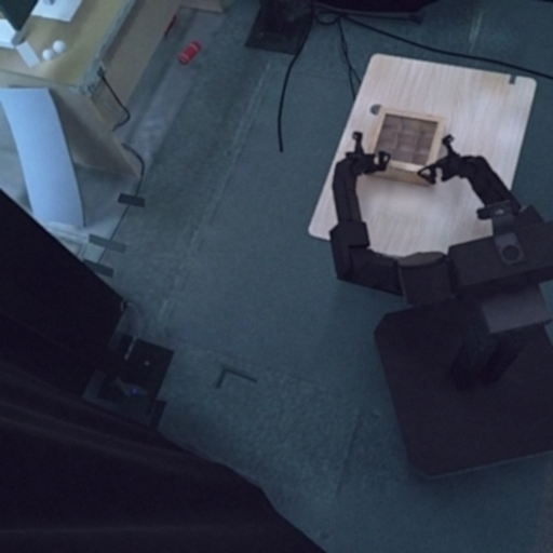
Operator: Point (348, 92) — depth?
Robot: Around 302 cm
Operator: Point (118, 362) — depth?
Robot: Around 243 cm
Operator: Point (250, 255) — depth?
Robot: Around 275 cm
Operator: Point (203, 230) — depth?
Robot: Around 284 cm
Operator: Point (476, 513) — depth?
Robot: Around 219 cm
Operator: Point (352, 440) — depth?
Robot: Around 236 cm
